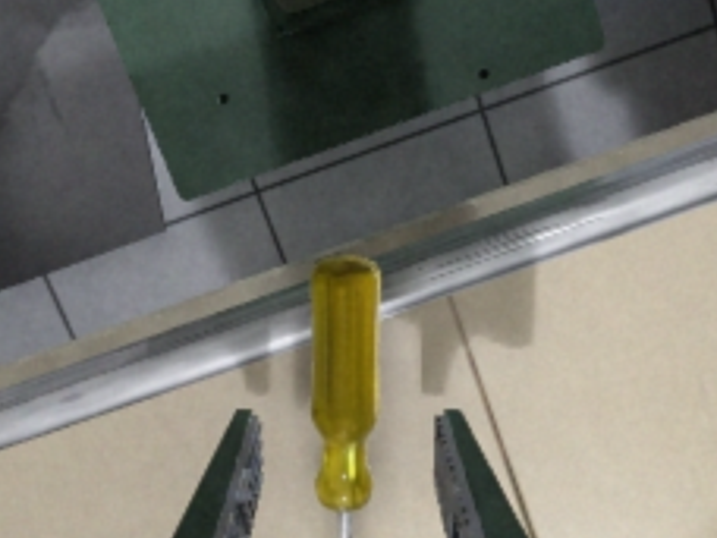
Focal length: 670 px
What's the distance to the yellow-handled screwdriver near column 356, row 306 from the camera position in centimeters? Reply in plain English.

The yellow-handled screwdriver near column 356, row 306 appears at a camera distance of 20.3 centimeters.

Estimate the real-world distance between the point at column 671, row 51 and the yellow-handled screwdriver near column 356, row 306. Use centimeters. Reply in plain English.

From the point at column 671, row 51 to the yellow-handled screwdriver near column 356, row 306 it is 109.0 centimeters.

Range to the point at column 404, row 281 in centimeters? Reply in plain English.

Measured from the camera, the point at column 404, row 281 is 22.7 centimeters away.

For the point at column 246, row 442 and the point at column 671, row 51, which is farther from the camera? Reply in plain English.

Seen from the camera, of the point at column 246, row 442 and the point at column 671, row 51 the further one is the point at column 671, row 51.

